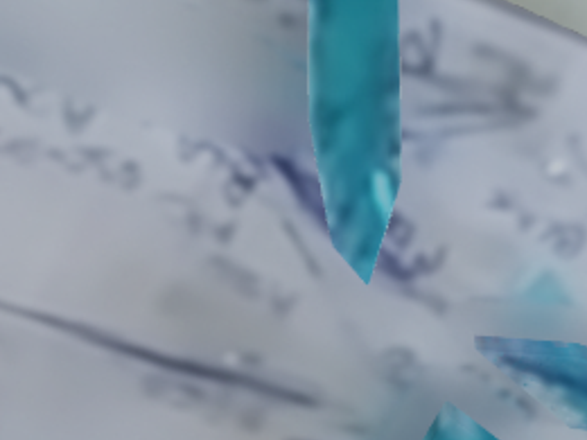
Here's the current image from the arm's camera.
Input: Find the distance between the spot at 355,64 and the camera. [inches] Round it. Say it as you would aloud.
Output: Six inches.
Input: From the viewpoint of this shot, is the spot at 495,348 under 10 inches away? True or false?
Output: True.
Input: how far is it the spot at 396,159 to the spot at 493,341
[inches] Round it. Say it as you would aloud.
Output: One inch.
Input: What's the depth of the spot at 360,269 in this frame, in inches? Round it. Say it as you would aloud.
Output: Seven inches.
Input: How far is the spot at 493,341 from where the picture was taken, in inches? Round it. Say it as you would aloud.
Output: Seven inches.
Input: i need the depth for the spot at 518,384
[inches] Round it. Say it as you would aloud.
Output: Seven inches.
